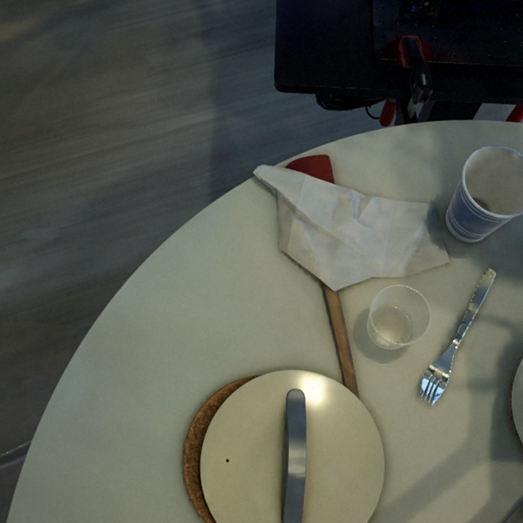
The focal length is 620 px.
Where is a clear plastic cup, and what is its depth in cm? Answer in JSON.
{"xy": [406, 316], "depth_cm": 75.3}
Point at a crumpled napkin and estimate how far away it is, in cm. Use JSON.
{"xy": [320, 241], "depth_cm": 75.9}
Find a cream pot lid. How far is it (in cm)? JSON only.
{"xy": [287, 431], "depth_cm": 66.1}
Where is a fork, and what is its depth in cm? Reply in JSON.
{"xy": [439, 367], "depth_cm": 73.4}
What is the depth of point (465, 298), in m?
0.766
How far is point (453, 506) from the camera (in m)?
0.688
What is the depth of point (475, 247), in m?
0.788
